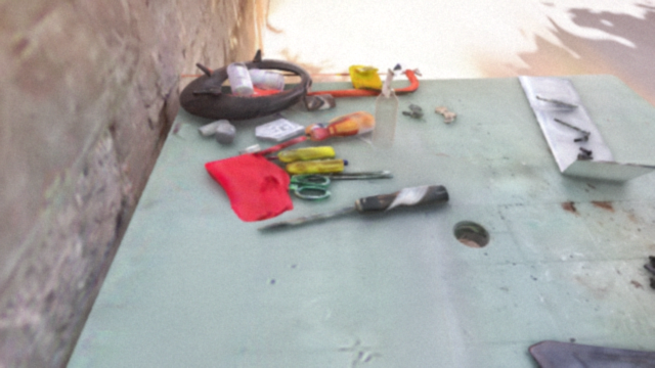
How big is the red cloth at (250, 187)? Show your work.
Real size ≈ 8.5 cm
Endpoints: (227, 193), (290, 179)
Size in the image = √((290 - 227)² + (193 - 179)²) = 65 px
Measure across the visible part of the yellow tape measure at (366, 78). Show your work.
Real size ≈ 5.4 cm
Endpoints: (351, 78), (380, 78)
Size in the image = 380 - 351 = 29 px
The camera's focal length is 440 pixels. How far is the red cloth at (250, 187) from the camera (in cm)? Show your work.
Depth = focal length × real size / size in the image = 440 × 8.5 / 65 = 57.5 cm
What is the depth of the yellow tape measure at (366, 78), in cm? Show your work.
Depth = focal length × real size / size in the image = 440 × 5.4 / 29 = 81.9 cm
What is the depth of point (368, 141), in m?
0.675
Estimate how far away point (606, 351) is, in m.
0.408
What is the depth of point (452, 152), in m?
0.656
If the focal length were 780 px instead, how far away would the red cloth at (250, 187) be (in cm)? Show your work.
Depth = focal length × real size / size in the image = 780 × 8.5 / 65 = 102.0 cm
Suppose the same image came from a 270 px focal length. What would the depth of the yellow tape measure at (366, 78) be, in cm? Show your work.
Depth = focal length × real size / size in the image = 270 × 5.4 / 29 = 50.3 cm
